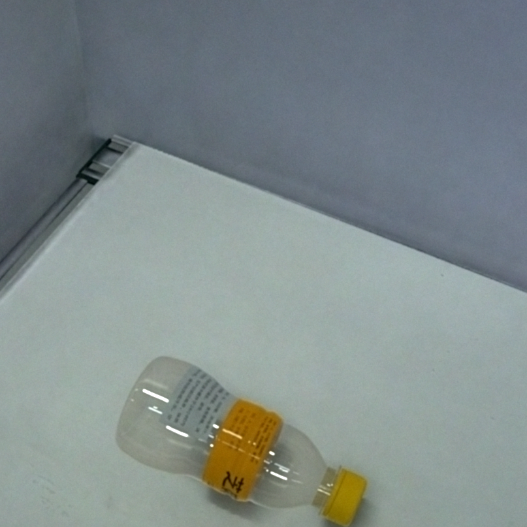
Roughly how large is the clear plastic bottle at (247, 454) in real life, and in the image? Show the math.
True size ≈ 13.3 cm
Endpoints: (128, 395), (335, 498)
Size in the image = √((335 - 128)² + (498 - 395)²) = 231 px
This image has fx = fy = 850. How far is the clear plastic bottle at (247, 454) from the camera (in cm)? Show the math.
Depth = focal length × true size / size in the image = 850 × 13.3 / 231 = 48.9 cm
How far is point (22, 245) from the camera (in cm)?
66.2
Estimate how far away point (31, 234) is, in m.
0.669
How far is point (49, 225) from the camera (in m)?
0.678
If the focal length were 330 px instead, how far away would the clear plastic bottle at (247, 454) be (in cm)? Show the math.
Depth = focal length × true size / size in the image = 330 × 13.3 / 231 = 19.0 cm
